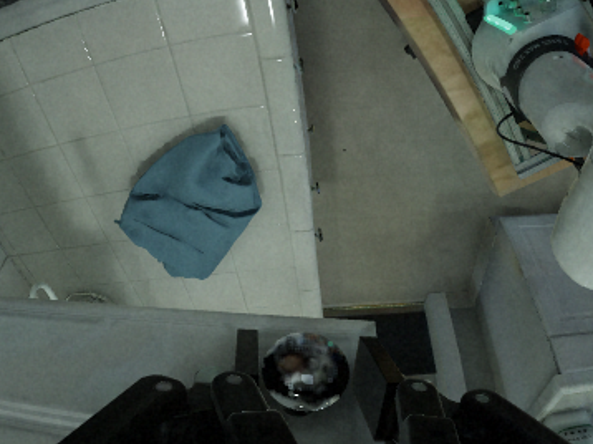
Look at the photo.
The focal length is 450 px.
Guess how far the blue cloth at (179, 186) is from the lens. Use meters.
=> around 0.639 m
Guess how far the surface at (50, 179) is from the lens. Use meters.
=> around 0.691 m
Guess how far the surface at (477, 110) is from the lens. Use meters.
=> around 0.737 m
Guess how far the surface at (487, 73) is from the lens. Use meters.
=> around 0.609 m
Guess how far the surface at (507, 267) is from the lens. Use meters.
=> around 1.746 m
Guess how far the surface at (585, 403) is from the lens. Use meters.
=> around 1.262 m
